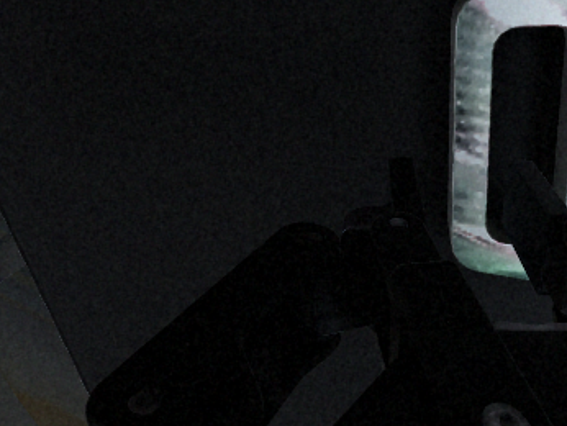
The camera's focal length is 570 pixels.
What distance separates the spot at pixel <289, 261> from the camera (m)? Around 0.112 m
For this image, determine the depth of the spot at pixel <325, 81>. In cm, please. Around 23.1 cm
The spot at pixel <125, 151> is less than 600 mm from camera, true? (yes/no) Yes
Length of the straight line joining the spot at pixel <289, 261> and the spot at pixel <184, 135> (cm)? Around 15.7 cm
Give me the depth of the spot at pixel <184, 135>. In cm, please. Around 25.7 cm
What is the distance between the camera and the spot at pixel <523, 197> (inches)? Around 5.7 in
